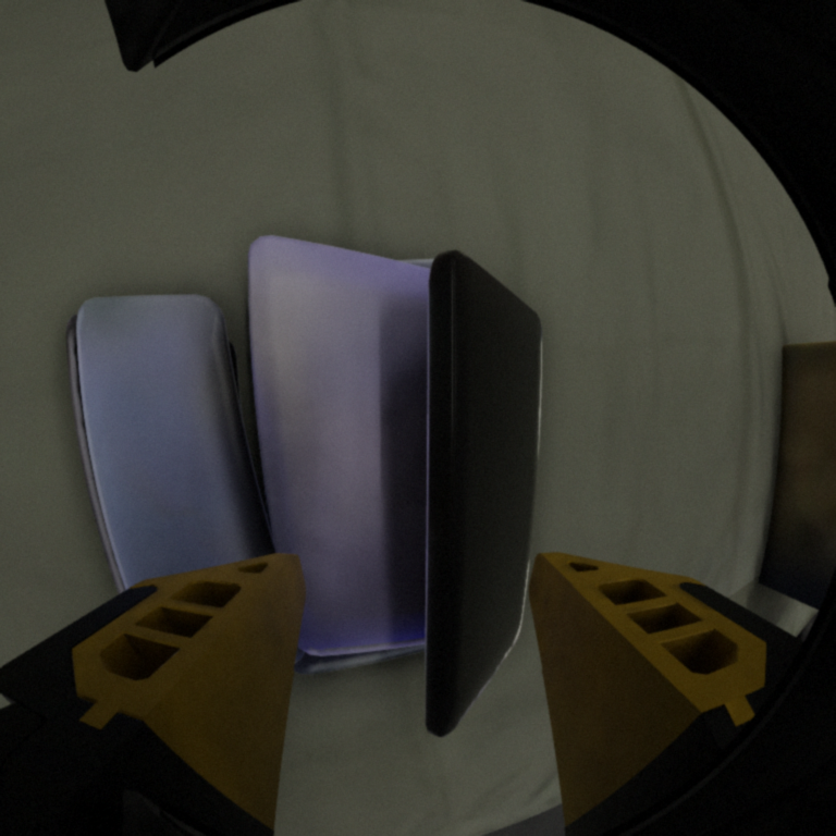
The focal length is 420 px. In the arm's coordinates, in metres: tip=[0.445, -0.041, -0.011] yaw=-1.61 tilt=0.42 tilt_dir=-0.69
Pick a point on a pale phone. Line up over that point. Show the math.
Pale phone: pixel (161, 443)
Going straight down, the gripper lands at: (373, 508)
Offset right in the image: about -0.078 m
Offset up in the image: about 0.025 m
Image right, in the arm's axes = (cos(yaw), sin(yaw)) = (cos(-1.61), sin(-1.61)) = (-0.039, -0.999)
Image up, in the arm's axes = (-sin(yaw), cos(yaw)) = (0.999, -0.039)
Move = offset right * image right + offset up * image up = -0.078 * (-0.039, -0.999) + 0.025 * (0.999, -0.039) = (0.028, 0.077) m
Target = tip + move = (0.445, -0.041) + (0.028, 0.077) = (0.473, 0.036) m
Distance to move = sqrt(0.028^2 + 0.077^2) = 0.082 m
Already lined up (within 0.02 m)? 0.082 >= 0.02, so no
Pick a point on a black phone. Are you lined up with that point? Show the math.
Black phone: pixel (487, 468)
Going straight down, the gripper lands at: (373, 508)
Offset right in the image: about 0.031 m
Offset up in the image: about 0.019 m
Image right, in the arm's axes = (cos(yaw), sin(yaw)) = (cos(-1.61), sin(-1.61)) = (-0.039, -0.999)
Image up, in the arm's axes = (-sin(yaw), cos(yaw)) = (0.999, -0.039)
Move = offset right * image right + offset up * image up = 0.031 * (-0.039, -0.999) + 0.019 * (0.999, -0.039) = (0.018, -0.032) m
Target = tip + move = (0.445, -0.041) + (0.018, -0.032) = (0.463, -0.073) m
Distance to move = sqrt(0.018^2 + (-0.032)^2) = 0.037 m
Lined up (within 0.02 m)? 0.037 >= 0.02, so no
